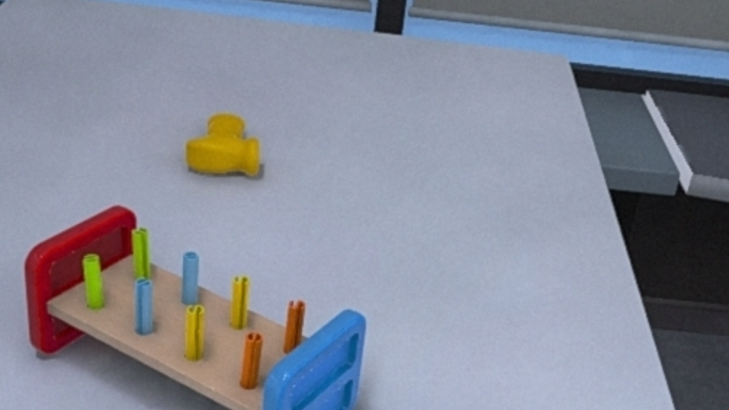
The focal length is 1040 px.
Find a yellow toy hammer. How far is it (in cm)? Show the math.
Location: (217, 147)
Opposite edges: (187, 141), (259, 145)
Span in the image = sqrt((259 - 187)^2 + (145 - 141)^2) = 72 px
Physical span ≈ 7.5 cm
Distance = focal length * physical span / span in the image = 1040 * 7.5 / 72 = 108.3 cm
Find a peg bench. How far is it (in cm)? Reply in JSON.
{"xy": [260, 386], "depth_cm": 72.1}
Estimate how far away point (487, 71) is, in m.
1.420
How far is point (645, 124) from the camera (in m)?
2.148
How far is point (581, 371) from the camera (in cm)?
86.2
